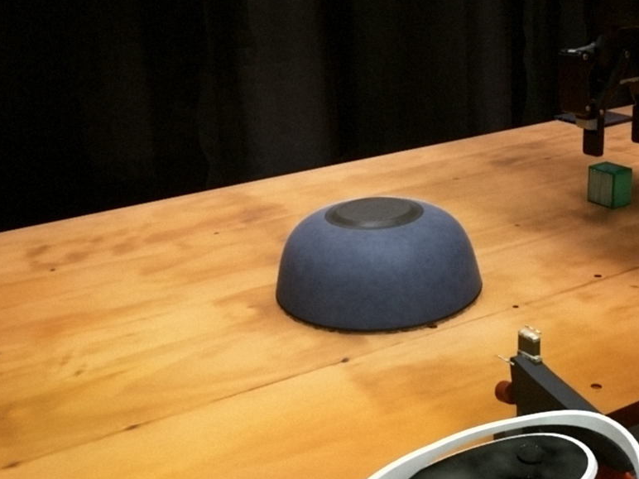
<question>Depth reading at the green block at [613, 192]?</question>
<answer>Seen from the camera, the green block at [613, 192] lies at a depth of 780 mm.</answer>
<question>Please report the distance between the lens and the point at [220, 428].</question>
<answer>The depth of the point at [220, 428] is 486 mm.</answer>
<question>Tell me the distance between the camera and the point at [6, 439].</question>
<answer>From where the picture was taken, the point at [6, 439] is about 495 mm away.</answer>
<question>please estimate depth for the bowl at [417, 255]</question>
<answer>Seen from the camera, the bowl at [417, 255] lies at a depth of 584 mm.</answer>
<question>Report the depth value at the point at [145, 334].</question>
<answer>Seen from the camera, the point at [145, 334] lies at a depth of 614 mm.</answer>
